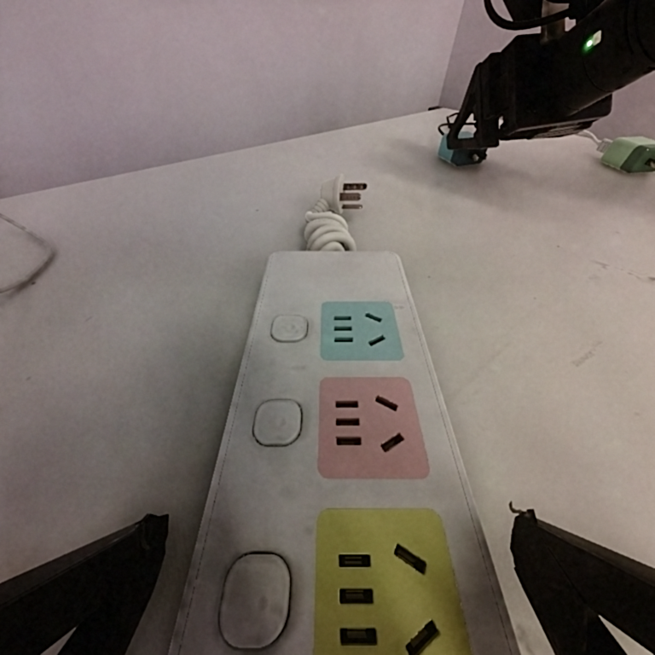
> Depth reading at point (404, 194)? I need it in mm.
278
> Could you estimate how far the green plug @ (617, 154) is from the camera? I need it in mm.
320
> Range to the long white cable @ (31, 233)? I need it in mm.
211
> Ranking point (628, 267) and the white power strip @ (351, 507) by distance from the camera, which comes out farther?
point (628, 267)
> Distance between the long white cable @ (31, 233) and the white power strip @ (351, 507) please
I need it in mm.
310
